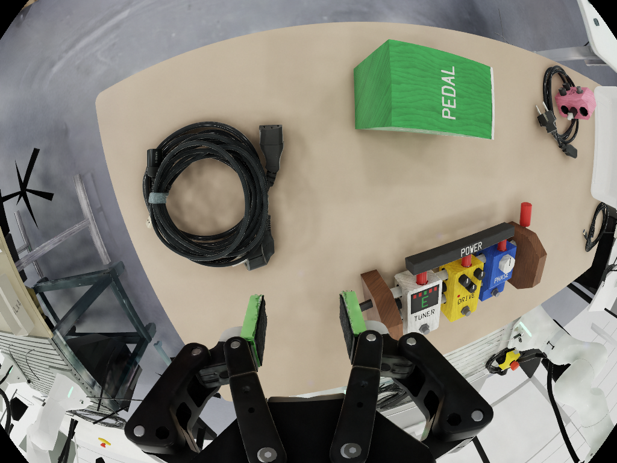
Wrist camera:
**I need the actual distance from the box at (456,102) to the thin black cable coil at (591,230), not the on-screen one. In inches, please.**
28.6 inches

**Depth-wise, which is further back, the thin black cable coil at (591,230) or the black power cable coil at (567,148)?**
the thin black cable coil

**quick check: the pink pedal at (564,111) or the box at (456,102) closer to cam?**
the box

**What depth does the camera see the power bar at (412,261) at? In inches, please.**
11.3 inches

